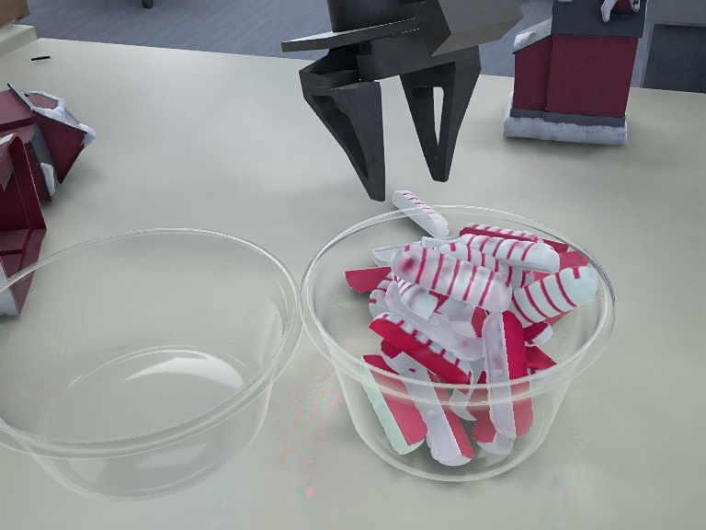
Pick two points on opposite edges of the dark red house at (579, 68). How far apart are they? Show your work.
Real size ≈ 8.0 cm
Endpoints: (514, 60), (632, 75)
Apparent size = √((632 − 514)² + (75 − 60)²) = 119 px
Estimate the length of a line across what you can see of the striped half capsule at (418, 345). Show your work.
Real size ≈ 5.1 cm
Endpoints: (376, 317), (472, 382)
Apparent size = √((472 − 376)² + (382 − 317)²) = 116 px
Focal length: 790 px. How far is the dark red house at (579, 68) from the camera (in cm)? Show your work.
Distance from the camera = focal length × real size / apparent size = 790 × 8.0 / 119 = 53.1 cm
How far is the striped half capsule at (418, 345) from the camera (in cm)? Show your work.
Distance from the camera = focal length × real size / apparent size = 790 × 5.1 / 116 = 34.7 cm
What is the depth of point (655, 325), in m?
0.409
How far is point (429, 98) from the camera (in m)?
0.505
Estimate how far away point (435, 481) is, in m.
0.333
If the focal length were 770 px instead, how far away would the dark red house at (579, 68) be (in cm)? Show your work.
Distance from the camera = focal length × real size / apparent size = 770 × 8.0 / 119 = 51.8 cm
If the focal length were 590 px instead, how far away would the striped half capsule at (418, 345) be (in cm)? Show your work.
Distance from the camera = focal length × real size / apparent size = 590 × 5.1 / 116 = 25.9 cm
